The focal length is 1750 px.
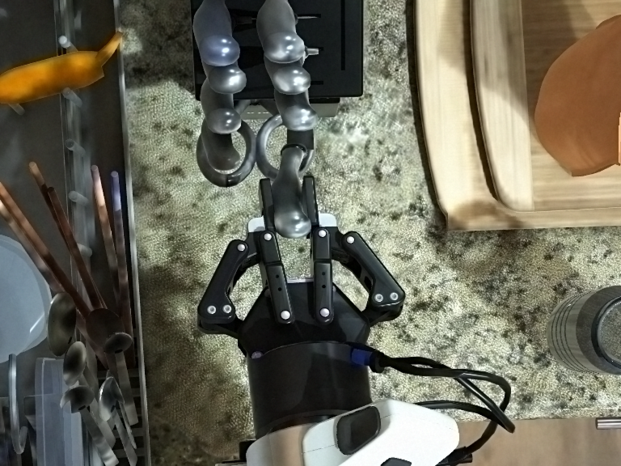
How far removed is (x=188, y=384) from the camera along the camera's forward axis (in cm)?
146.4

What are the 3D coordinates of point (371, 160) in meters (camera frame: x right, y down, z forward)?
(0.052, -0.061, 1.480)

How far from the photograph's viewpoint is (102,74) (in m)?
1.376

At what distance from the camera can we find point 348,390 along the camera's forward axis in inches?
41.77

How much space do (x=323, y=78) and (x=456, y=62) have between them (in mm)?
191

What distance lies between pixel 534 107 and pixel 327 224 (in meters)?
0.375

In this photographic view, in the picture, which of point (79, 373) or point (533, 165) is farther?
point (533, 165)

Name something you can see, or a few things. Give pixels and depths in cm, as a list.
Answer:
- spoon (117, 342): 129.1 cm
- knife (289, 196): 114.4 cm

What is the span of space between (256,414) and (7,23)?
0.532 meters

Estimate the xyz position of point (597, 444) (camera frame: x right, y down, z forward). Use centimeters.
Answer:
(38.0, 27.9, 231.5)

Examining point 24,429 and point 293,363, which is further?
point 24,429

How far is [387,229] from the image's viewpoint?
4.844ft

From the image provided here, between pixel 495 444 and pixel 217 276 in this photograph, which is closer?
pixel 217 276

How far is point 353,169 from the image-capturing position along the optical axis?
148.0 centimetres

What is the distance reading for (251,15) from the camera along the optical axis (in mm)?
1291

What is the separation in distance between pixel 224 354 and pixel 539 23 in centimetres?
38.2

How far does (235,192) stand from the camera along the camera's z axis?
1476 millimetres

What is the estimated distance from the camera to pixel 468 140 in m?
1.467
